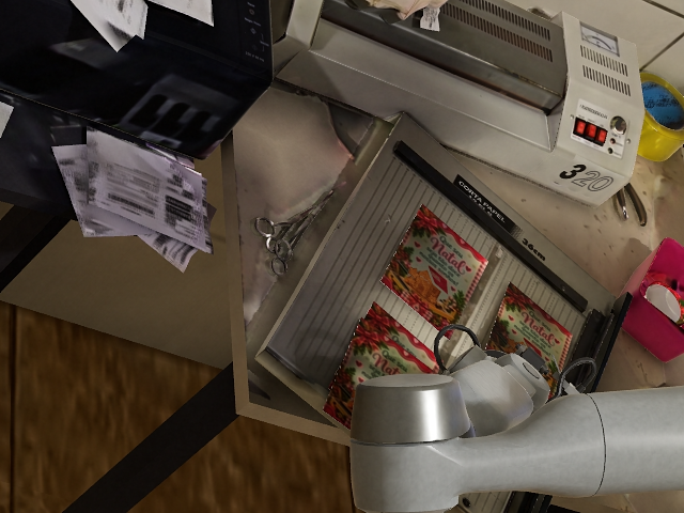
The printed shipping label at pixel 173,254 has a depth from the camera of two hundred sixty-seven centimetres.
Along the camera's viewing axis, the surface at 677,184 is three hundred twenty-one centimetres out.
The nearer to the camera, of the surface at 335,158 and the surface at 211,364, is the surface at 335,158.
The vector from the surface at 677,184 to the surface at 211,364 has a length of eighty-three centimetres.
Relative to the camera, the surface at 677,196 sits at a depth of three hundred twenty centimetres.
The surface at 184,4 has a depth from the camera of two hundred sixty-two centimetres.
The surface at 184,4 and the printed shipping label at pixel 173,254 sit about twenty-seven centimetres from each other.
